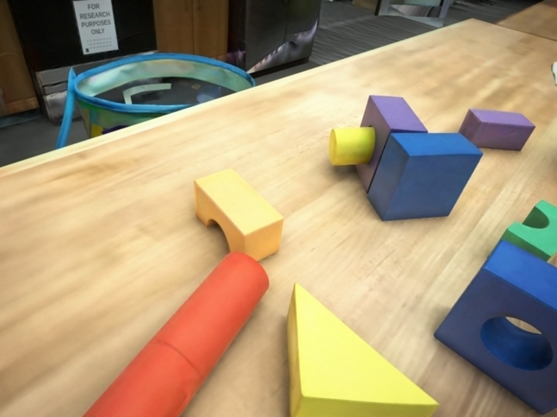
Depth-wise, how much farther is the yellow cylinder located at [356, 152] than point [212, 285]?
0.144m

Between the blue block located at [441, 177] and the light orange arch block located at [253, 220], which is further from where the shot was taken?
The blue block

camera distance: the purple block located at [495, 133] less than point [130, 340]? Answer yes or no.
No

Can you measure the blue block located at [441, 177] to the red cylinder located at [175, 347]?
0.264m

